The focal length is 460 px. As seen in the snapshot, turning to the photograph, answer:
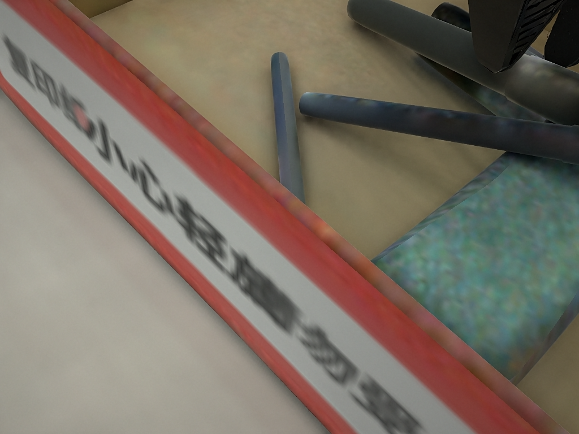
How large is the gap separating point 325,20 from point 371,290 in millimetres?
184

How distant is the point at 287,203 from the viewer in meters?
0.083

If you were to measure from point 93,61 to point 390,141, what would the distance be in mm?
115

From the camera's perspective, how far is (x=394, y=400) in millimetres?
93

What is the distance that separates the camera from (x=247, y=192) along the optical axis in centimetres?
9.1

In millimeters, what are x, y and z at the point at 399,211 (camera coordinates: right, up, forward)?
(40, 2, 166)

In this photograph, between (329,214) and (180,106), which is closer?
(180,106)

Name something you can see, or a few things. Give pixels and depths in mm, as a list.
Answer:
- pen (488, 136): 139 mm

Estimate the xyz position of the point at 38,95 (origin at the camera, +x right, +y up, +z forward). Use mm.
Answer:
(-81, 40, 148)

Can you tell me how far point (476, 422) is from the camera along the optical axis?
0.077m

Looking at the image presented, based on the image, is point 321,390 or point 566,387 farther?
point 566,387

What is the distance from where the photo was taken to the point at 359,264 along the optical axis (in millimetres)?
78

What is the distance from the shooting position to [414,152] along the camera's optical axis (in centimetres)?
18.2

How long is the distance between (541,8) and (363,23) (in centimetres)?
10.1

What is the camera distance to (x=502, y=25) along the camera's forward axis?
0.129 m

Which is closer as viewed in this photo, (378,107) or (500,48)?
(500,48)

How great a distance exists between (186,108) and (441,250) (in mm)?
73

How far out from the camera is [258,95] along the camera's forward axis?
19.3 cm
